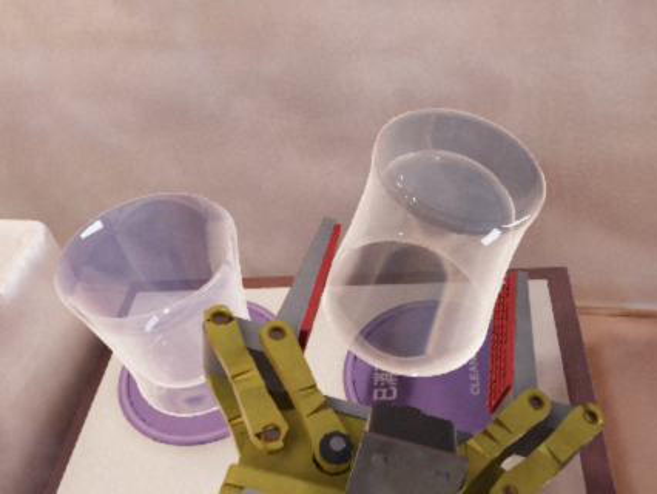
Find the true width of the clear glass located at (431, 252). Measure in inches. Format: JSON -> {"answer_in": 2.3}
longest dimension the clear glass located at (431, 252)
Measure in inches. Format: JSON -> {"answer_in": 4.1}
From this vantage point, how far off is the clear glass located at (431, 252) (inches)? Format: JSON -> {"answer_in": 8.5}
